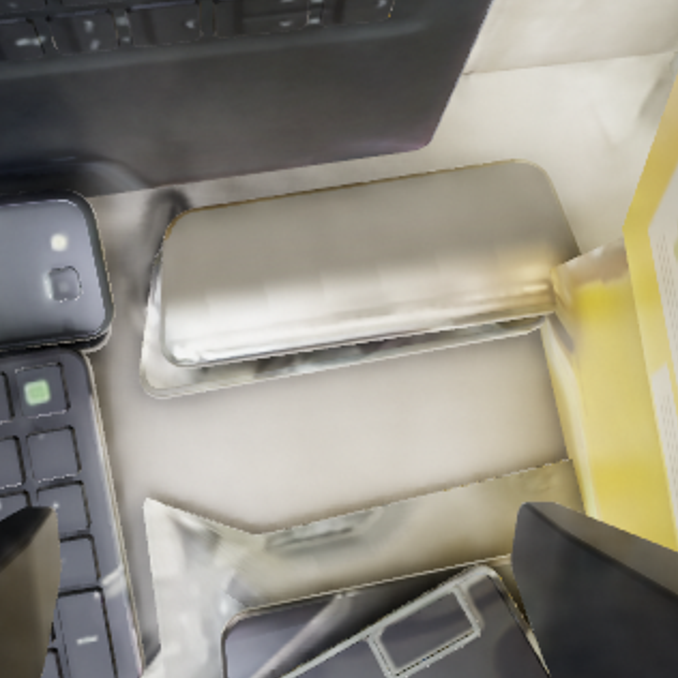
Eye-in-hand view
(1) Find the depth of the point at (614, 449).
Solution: about 26.5 cm
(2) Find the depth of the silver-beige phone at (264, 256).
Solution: about 29.1 cm
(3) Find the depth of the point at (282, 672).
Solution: about 27.0 cm
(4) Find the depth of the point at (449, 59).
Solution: about 24.5 cm
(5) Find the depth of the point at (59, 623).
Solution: about 26.1 cm
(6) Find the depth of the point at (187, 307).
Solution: about 28.4 cm
